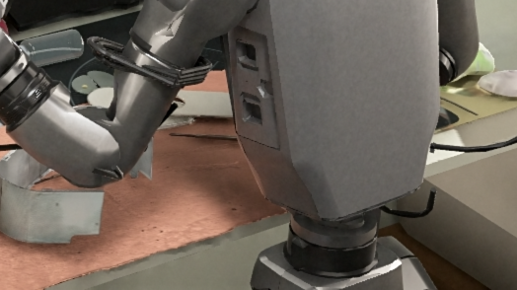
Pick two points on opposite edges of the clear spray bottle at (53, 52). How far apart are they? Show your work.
Actual size ≈ 3.3 cm
Edges: (49, 34), (56, 63)
Apparent size = sqrt((56 - 49)^2 + (63 - 34)^2) = 30 px
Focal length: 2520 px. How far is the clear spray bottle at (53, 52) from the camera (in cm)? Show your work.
Distance from the camera = focal length * actual size / apparent size = 2520 * 3.3 / 30 = 277.2 cm
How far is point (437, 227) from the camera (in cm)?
354.5
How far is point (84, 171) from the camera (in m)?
2.356
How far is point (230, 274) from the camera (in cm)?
349.6
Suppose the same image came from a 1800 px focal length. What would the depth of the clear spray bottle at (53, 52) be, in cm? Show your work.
Distance from the camera = focal length * actual size / apparent size = 1800 * 3.3 / 30 = 198.0 cm
